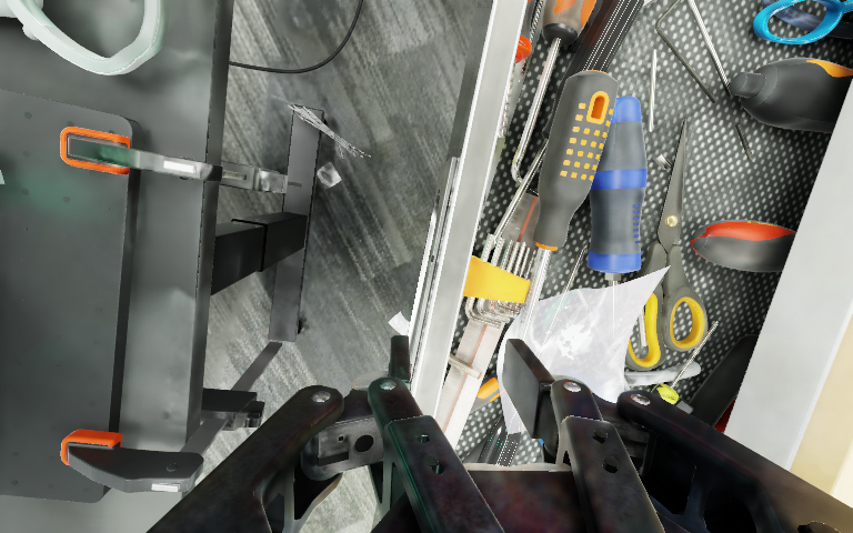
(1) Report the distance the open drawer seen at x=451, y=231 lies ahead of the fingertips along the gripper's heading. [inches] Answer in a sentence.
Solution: The fingertips would draw level with the open drawer seen at x=451, y=231 after a forward move of 2.5 inches.
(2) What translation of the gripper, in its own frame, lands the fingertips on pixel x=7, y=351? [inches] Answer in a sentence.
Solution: In the end effector's own frame, reaching pixel x=7, y=351 takes a move of 12.2 inches to the left, 1.9 inches down and 5.0 inches forward.
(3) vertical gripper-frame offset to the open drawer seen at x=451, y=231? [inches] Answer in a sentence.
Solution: In the tool frame, the up-or-down offset from the tool line to the open drawer seen at x=451, y=231 is 1.8 inches up.
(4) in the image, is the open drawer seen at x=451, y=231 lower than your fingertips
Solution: No.
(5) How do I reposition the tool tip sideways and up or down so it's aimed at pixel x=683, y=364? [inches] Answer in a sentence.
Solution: Lining up the fingers on pixel x=683, y=364 means moving them 8.1 inches to the right and 2.8 inches down.
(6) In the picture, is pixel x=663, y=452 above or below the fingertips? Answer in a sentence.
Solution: Pixel x=663, y=452 appears below the fingertips in the picture.
